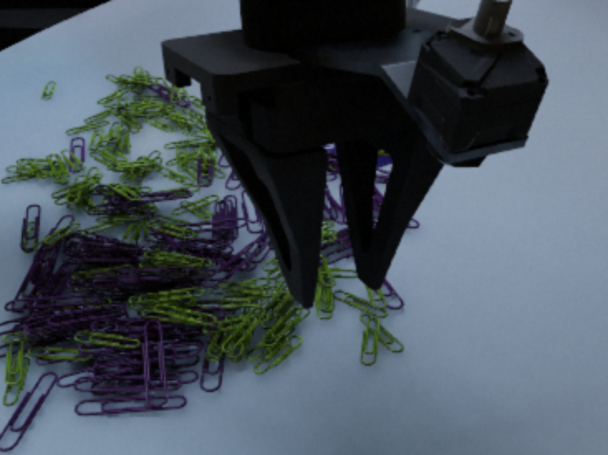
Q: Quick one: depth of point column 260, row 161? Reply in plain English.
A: Point column 260, row 161 sits about 28.3 centimeters away.
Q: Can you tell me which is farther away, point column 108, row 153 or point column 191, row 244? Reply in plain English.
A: It would be point column 108, row 153.
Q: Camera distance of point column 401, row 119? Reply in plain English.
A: Somewhere near 29.2 centimeters.
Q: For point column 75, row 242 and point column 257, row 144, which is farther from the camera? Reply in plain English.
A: Looks like point column 75, row 242.
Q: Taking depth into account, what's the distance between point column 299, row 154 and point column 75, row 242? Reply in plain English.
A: Roughly 23.0 centimeters.
